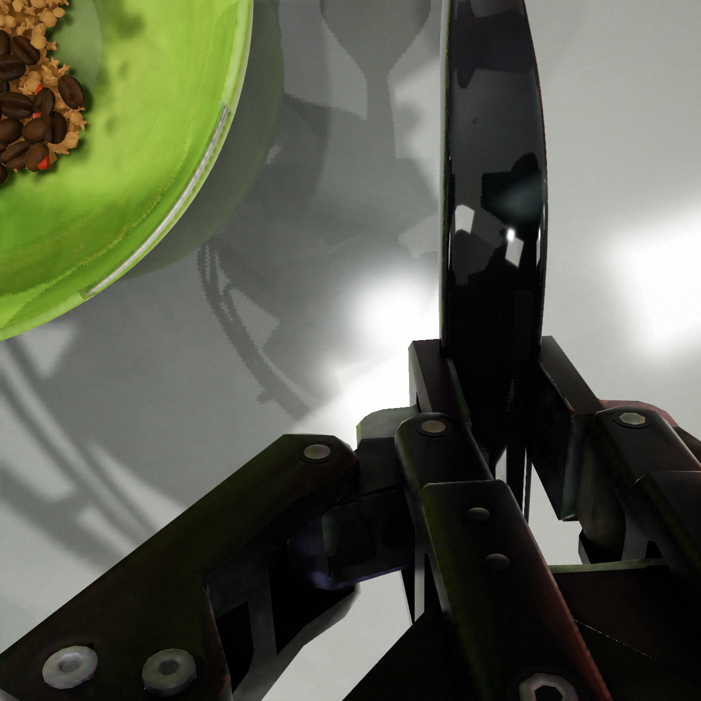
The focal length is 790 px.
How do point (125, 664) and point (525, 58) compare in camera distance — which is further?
point (525, 58)

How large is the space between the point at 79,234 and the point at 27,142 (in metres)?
0.038

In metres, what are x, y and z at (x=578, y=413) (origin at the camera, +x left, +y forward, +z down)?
(-0.038, 0.131, 0.011)

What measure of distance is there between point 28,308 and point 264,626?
0.526 feet

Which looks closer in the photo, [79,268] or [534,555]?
[534,555]

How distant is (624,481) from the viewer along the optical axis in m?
0.108

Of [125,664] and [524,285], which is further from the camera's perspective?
[524,285]

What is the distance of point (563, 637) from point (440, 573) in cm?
1.6

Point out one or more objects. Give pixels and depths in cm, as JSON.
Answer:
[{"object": "food", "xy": [59, 107], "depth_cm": 27.1}]

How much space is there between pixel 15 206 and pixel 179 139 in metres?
0.065

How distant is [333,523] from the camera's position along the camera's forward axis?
11.4 centimetres

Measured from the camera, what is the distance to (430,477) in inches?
4.26

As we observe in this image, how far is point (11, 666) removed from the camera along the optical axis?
0.259 feet

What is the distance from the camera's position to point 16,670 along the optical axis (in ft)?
0.257

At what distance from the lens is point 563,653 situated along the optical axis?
0.239 feet

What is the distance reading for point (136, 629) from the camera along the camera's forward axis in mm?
83

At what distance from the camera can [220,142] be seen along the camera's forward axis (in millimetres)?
207

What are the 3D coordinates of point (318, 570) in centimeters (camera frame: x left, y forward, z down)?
(0.5, 11.8, 3.3)
